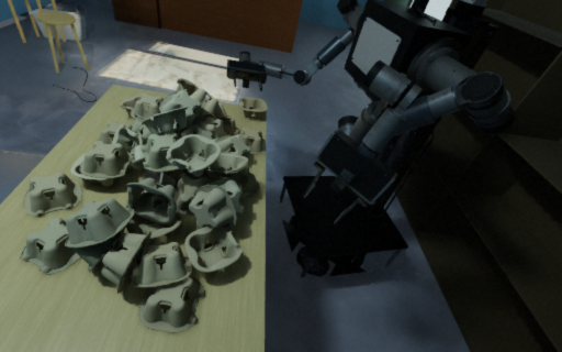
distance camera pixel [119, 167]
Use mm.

687

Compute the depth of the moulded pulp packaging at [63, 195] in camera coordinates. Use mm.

635

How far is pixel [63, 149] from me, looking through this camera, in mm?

784

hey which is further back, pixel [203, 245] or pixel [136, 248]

pixel [203, 245]

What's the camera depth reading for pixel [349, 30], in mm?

1184

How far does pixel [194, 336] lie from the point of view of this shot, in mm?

508

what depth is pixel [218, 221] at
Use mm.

610

